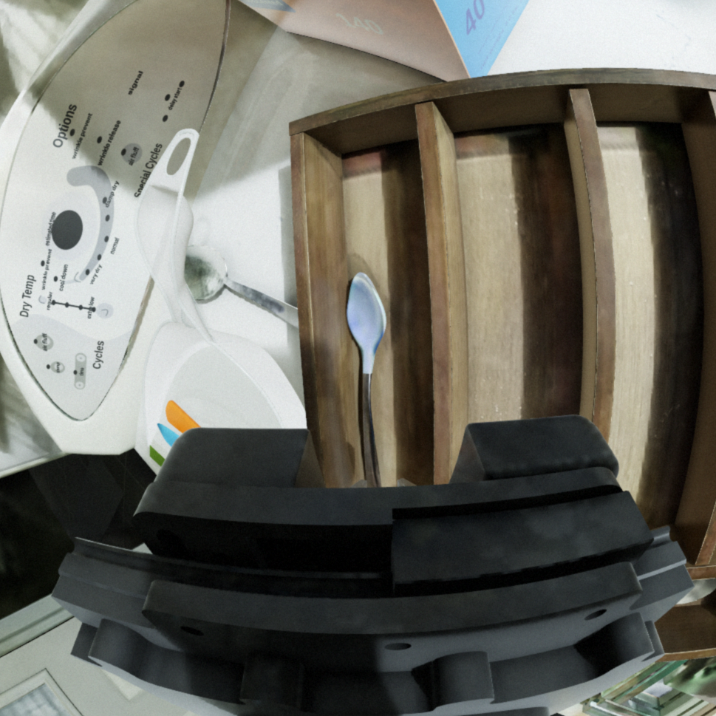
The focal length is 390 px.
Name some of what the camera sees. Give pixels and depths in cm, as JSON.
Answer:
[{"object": "metal spoon", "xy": [208, 270], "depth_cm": 28.0}, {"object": "small light blue spoon", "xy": [360, 316], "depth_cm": 22.4}]

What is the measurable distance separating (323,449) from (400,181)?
0.155 m

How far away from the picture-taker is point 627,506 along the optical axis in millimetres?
36

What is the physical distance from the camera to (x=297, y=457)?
0.154ft

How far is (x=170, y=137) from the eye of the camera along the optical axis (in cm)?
22.7

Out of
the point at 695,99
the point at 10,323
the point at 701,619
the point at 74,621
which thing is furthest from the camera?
the point at 74,621

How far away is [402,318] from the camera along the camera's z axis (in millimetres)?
218

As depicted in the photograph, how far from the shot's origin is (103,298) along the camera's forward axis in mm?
264

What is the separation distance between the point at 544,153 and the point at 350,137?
0.105 m

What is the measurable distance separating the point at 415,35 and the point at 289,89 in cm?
12.7

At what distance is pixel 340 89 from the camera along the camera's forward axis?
0.217 metres

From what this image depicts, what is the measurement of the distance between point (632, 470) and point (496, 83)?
0.678ft

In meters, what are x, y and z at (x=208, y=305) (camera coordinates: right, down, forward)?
(-0.118, -0.041, 0.292)

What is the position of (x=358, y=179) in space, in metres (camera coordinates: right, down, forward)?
(0.000, -0.105, 0.216)

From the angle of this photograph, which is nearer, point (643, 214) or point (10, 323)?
point (643, 214)

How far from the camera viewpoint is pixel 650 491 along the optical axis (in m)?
0.168

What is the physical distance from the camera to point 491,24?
14.0cm

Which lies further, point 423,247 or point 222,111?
point 222,111
